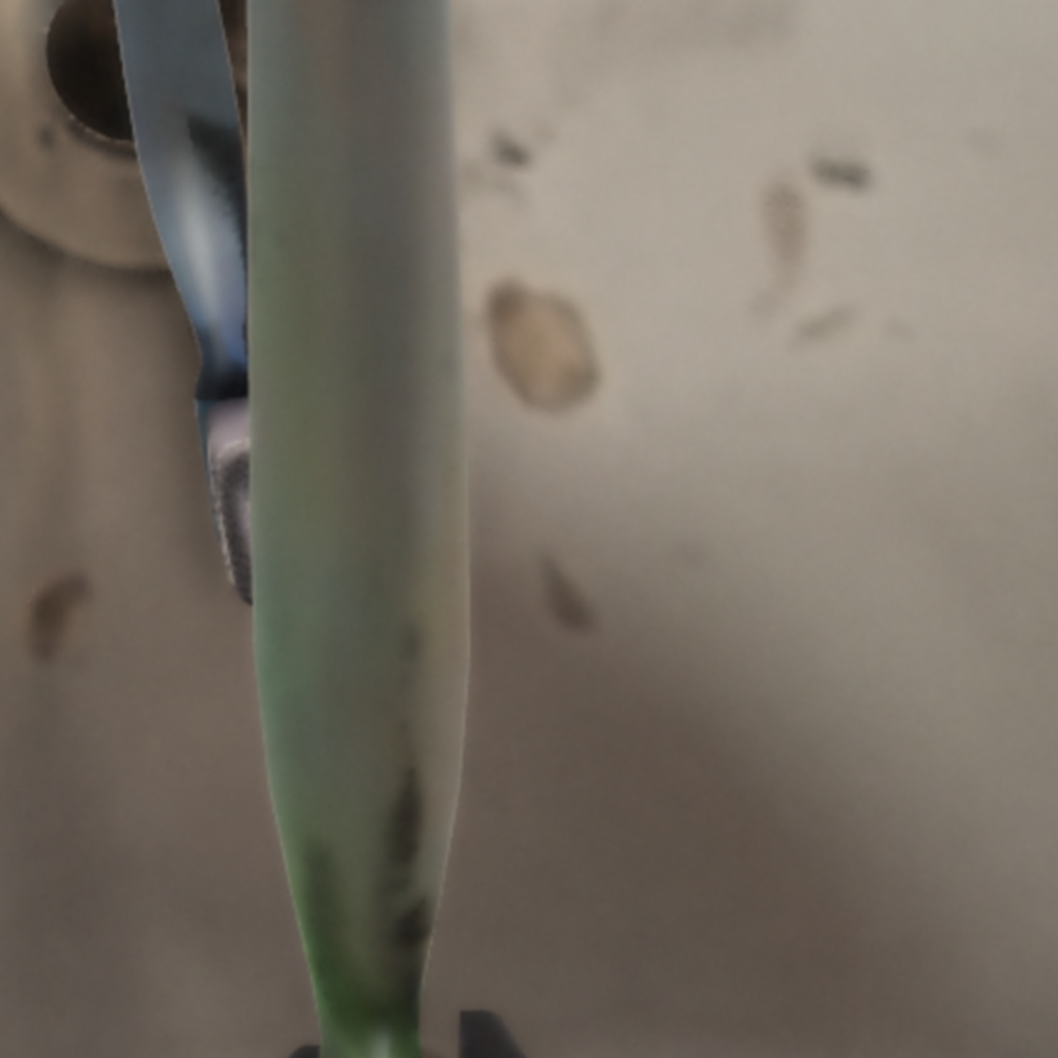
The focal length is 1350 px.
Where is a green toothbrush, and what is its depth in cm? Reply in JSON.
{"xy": [331, 368], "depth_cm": 7.3}
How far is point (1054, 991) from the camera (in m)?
0.188
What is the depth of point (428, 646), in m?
0.079
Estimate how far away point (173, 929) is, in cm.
23.8
